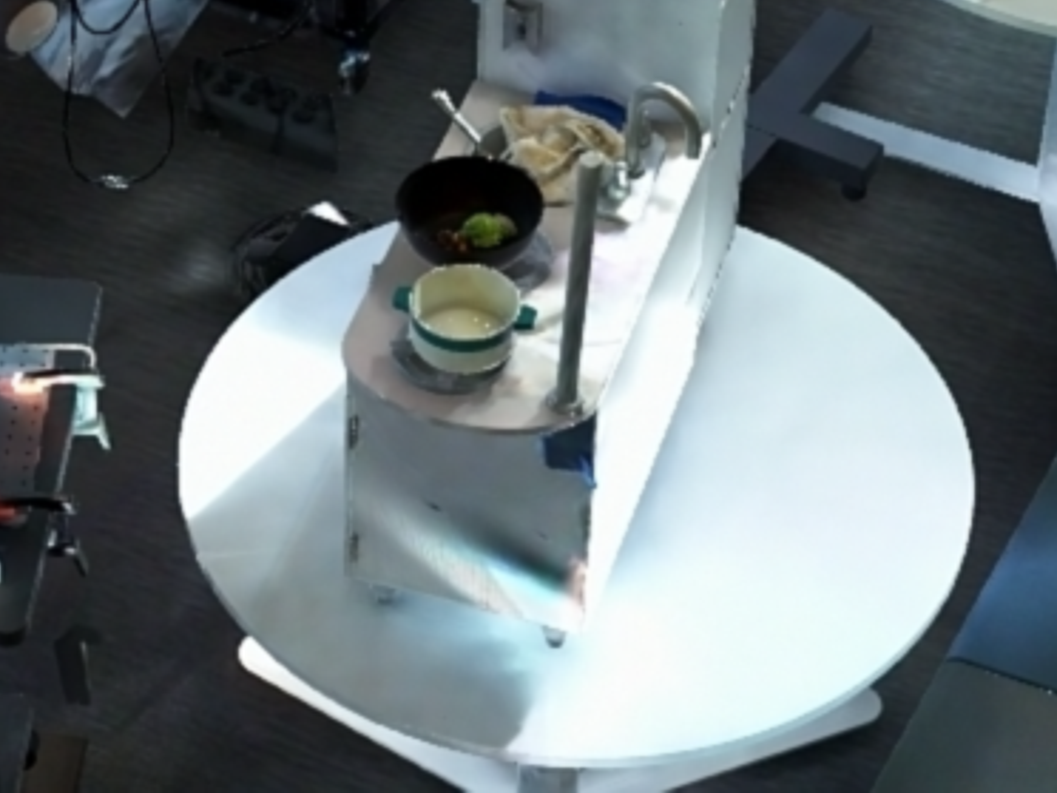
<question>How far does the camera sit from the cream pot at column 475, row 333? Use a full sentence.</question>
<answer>In this image, the depth of the cream pot at column 475, row 333 is roughly 4.24 metres.</answer>
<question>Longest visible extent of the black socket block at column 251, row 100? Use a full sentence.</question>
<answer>Tip to tip, the black socket block at column 251, row 100 measures about 0.28 metres.</answer>
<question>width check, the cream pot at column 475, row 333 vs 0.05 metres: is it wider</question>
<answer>Yes.</answer>
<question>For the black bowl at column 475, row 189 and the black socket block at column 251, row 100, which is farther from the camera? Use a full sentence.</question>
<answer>As for the black bowl at column 475, row 189 and the black socket block at column 251, row 100, the farther away is the black socket block.</answer>
